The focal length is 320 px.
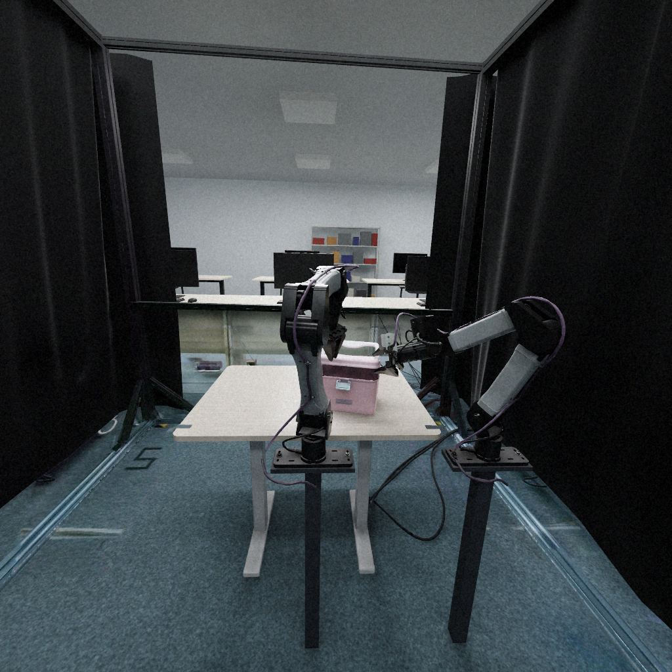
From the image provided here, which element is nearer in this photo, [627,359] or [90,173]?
[627,359]

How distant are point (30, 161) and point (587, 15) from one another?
2.27 m

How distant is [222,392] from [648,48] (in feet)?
5.88

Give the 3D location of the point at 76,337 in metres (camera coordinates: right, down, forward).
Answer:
(-1.411, 0.009, 1.729)

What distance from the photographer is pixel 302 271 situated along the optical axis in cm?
287.8

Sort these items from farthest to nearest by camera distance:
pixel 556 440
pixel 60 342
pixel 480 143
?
pixel 480 143
pixel 60 342
pixel 556 440

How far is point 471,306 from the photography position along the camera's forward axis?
2.25 metres

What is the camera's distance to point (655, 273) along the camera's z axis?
97.2 centimetres

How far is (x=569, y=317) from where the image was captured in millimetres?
1237

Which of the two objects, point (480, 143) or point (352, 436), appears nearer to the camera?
point (352, 436)

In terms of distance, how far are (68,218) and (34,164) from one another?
0.825 feet

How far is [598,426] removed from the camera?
1.16m

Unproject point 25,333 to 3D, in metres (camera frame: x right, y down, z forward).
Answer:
(-1.408, -0.013, 1.444)

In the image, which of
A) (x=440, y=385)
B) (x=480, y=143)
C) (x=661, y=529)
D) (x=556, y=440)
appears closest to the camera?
(x=661, y=529)

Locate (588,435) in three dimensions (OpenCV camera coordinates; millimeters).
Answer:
(943, 371, 1188)

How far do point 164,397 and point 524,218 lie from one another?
8.111 ft

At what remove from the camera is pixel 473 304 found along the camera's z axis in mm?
2248

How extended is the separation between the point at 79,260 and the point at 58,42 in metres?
0.96

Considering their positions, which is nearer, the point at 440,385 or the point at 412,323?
the point at 412,323

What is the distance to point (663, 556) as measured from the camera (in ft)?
2.96

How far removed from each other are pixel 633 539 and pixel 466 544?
0.56 meters

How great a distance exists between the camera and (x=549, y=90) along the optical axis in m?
1.36

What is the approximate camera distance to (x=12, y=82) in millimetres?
1251
